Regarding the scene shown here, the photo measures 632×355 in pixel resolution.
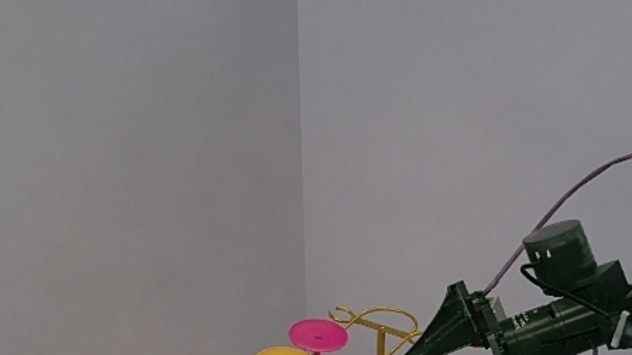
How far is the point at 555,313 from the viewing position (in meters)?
1.028

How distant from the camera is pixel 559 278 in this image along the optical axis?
1014 mm

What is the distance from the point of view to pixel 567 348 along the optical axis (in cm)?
102.3

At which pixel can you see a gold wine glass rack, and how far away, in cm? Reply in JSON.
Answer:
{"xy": [409, 335], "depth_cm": 130.4}

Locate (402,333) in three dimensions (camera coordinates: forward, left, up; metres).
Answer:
(1.316, -0.109, -0.197)

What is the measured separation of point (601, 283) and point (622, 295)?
0.037 meters

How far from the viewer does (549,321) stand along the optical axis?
102.4cm

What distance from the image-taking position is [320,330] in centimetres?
130.8

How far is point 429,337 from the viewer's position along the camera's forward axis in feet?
3.339

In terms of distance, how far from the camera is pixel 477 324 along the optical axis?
1044mm

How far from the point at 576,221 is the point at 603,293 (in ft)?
0.253

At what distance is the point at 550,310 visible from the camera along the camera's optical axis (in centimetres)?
103.5

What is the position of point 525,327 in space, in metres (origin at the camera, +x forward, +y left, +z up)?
(1.027, -0.204, -0.147)

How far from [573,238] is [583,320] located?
80 millimetres
